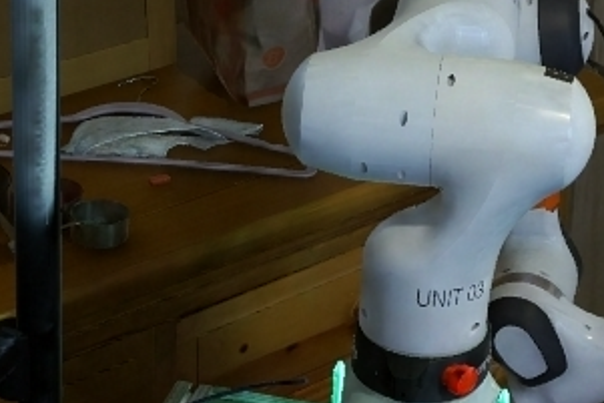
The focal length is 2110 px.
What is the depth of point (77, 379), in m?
2.148
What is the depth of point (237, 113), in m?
2.430
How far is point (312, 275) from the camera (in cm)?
233.8
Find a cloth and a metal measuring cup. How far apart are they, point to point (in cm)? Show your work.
Cloth: pixel (111, 129), depth ≈ 232.3 cm
Metal measuring cup: pixel (91, 237), depth ≈ 211.1 cm
Gap in the image plane ≈ 11.6 cm
Depth gap = 232.3 - 211.1 = 21.2 cm
Total distance = sqrt(gap in the image plane^2 + depth gap^2) = sqrt(11.6^2 + 21.2^2) = 24.2 cm
